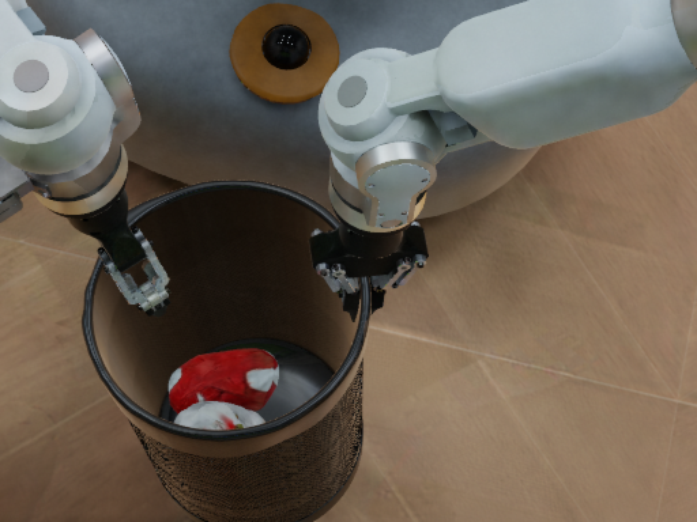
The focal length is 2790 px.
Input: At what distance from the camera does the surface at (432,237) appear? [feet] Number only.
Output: 8.8
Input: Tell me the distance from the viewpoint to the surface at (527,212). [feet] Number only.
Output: 8.9
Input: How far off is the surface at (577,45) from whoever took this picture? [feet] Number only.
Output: 6.3
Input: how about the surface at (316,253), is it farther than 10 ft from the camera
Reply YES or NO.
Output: NO
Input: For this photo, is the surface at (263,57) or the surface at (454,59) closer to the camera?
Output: surface at (454,59)
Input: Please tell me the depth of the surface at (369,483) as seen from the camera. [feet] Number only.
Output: 8.5
